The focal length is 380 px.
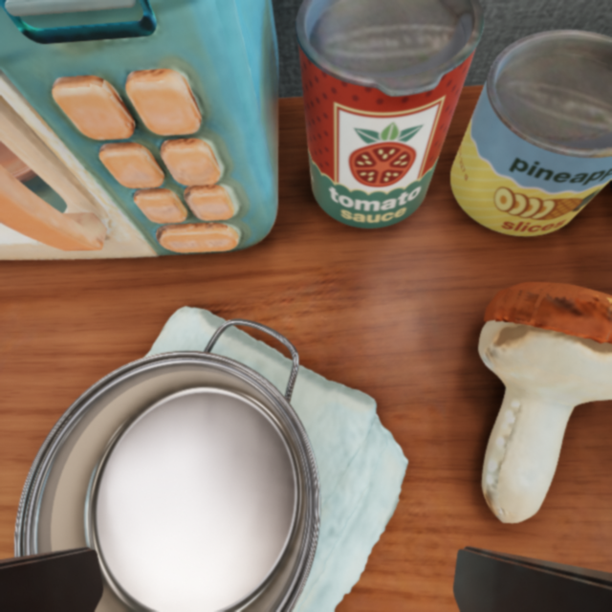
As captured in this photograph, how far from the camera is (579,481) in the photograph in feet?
0.49

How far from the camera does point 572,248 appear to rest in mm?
185

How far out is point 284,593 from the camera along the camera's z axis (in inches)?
4.51

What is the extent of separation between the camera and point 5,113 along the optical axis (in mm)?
114

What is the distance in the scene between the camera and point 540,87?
16.0 centimetres

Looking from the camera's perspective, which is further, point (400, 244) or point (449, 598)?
point (400, 244)

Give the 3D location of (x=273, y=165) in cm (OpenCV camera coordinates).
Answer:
(-1.3, -5.7, 15.7)

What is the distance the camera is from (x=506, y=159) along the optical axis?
155 millimetres

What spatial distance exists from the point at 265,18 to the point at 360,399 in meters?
0.16

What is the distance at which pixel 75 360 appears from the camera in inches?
7.21

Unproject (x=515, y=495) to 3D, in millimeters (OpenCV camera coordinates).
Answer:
(72, 66, 133)

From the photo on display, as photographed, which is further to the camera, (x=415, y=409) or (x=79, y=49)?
(x=415, y=409)

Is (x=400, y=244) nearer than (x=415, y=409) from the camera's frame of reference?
No

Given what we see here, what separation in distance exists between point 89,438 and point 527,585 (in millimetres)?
148

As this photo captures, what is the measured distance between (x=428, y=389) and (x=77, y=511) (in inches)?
5.78

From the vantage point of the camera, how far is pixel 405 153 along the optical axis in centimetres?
14.9

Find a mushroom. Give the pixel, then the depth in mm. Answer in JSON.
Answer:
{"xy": [553, 370], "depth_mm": 127}

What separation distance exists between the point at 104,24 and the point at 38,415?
162 millimetres

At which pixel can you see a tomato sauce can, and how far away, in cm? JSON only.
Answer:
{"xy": [354, 124], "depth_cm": 13.8}
